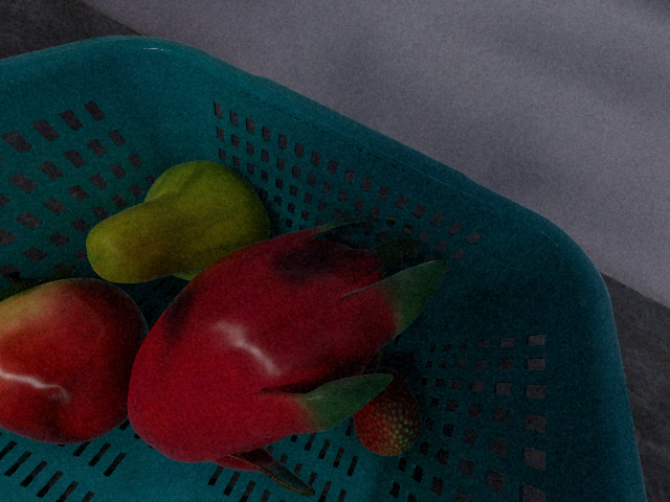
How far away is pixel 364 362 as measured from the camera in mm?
102

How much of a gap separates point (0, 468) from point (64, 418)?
0.060m

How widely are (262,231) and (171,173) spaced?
56mm

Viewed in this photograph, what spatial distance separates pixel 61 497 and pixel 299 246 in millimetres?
159

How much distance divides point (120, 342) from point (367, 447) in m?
0.127

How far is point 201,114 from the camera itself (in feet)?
0.495

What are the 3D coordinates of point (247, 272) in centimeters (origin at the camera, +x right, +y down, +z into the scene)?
(-3.2, 0.8, 9.6)

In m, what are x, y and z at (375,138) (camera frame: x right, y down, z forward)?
(0.022, -0.056, 0.117)

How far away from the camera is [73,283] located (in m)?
0.120

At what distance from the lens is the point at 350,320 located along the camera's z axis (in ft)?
0.304

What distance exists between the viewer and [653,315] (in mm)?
211

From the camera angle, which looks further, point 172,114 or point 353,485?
point 172,114

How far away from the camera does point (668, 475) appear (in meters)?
0.145

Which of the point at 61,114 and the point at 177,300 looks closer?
the point at 177,300

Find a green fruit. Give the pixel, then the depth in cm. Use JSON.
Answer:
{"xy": [135, 247], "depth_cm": 11.0}

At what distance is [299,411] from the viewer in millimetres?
78

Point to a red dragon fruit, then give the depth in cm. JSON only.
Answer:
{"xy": [269, 372], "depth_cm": 8.4}

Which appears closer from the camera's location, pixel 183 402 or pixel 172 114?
pixel 183 402

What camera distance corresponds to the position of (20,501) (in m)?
0.120
